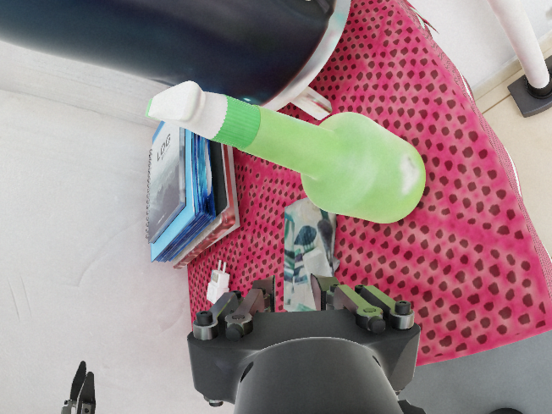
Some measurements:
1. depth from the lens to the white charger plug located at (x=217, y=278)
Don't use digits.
Four hundred ninety millimetres.
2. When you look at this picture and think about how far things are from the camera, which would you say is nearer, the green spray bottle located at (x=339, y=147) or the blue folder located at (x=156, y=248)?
The green spray bottle.
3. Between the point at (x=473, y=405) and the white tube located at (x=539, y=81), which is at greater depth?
The white tube located at (x=539, y=81).
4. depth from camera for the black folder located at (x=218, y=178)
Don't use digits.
Four hundred ninety-seven millimetres.
